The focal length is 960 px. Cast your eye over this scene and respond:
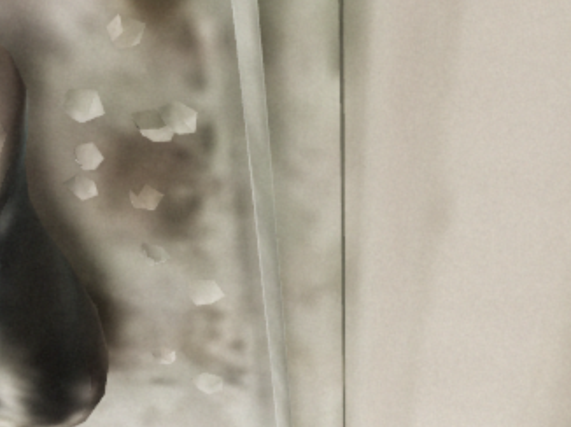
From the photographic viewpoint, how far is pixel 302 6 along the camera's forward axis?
12.7cm

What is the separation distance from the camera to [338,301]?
0.548ft

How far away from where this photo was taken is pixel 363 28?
0.127 m

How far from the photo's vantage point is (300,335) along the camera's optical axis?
0.175 metres

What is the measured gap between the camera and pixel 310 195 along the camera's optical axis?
0.150 m

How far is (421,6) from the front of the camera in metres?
0.124

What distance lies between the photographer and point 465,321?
165 millimetres

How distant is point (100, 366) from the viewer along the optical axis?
0.616ft

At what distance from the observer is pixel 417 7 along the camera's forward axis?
12.4cm

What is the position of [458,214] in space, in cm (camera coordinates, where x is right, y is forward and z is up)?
(2.7, 14.8, 0.0)
